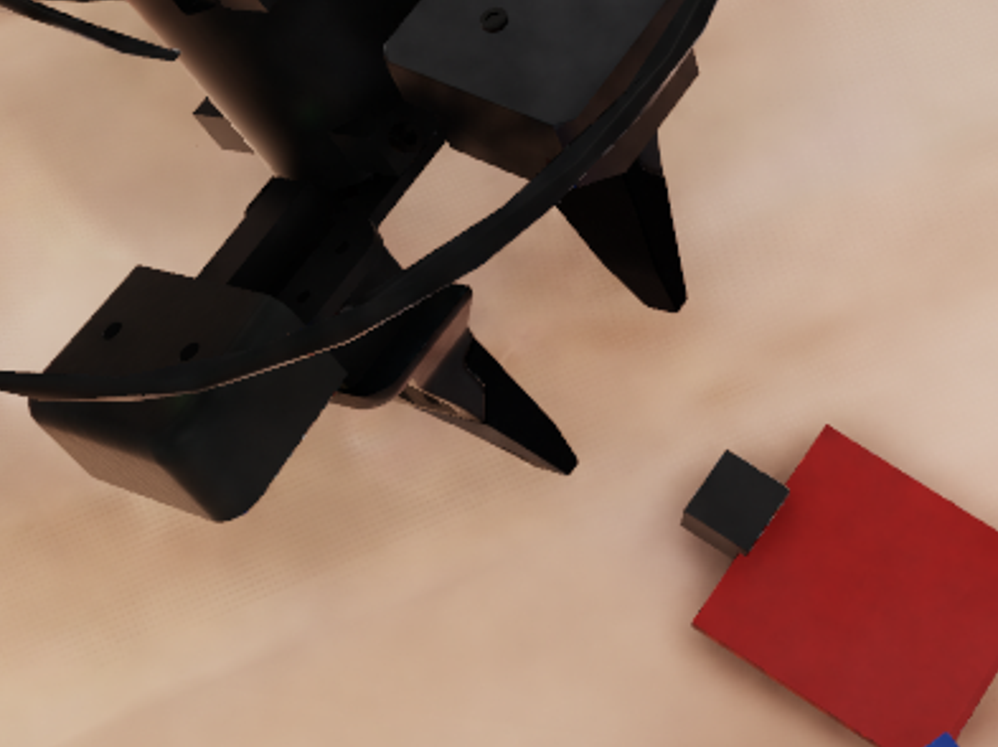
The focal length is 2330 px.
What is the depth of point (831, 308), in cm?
54.8
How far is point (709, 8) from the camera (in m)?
0.351
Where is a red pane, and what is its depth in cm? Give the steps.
Pixel: (910, 598)
Opposite edges: (698, 490), (995, 675)
Size in pixels = √((995 − 698)² + (675 − 490)²) = 350 px
True size ≈ 7.6 cm
Depth = focal length × true size / size in pixels = 2330 × 7.6 / 350 = 50.6 cm
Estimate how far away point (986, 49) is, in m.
0.579
